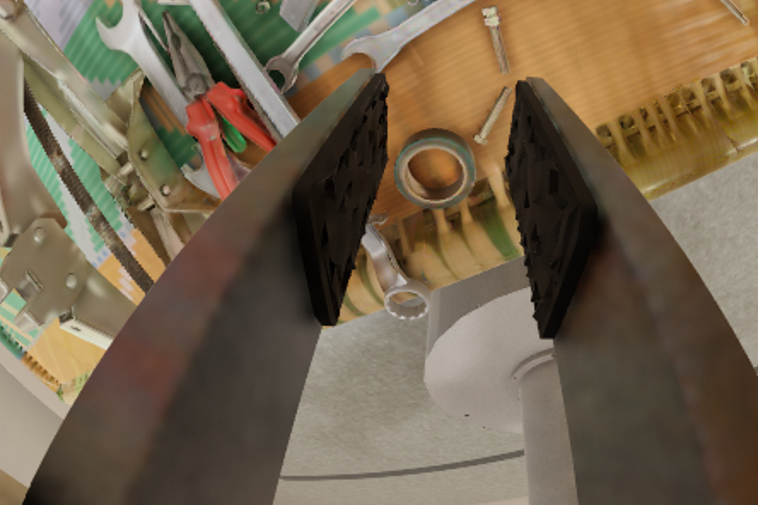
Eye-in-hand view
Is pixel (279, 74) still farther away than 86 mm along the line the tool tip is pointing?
yes
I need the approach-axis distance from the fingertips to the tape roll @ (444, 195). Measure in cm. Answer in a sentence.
The forward offset of the tape roll @ (444, 195) from the gripper's fingertips along the tool axis is 13.8 cm.
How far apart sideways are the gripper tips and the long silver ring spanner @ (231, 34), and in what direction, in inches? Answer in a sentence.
The TCP must translate sideways to align with the long silver ring spanner @ (231, 34), by 4.9 in to the left.
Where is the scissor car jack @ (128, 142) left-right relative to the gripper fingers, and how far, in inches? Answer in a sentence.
Laterally, the scissor car jack @ (128, 142) lies away from the gripper tips by 8.8 in to the left.
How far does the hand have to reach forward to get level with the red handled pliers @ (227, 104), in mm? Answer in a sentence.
Counting only the direction the gripper points, the red handled pliers @ (227, 104) is ahead of the jaw tips by 130 mm.
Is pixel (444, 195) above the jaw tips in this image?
No.
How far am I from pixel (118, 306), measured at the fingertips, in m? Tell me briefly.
Straight-line range from the fingertips to pixel (118, 306): 0.235 m.
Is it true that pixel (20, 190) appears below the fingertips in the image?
Yes.
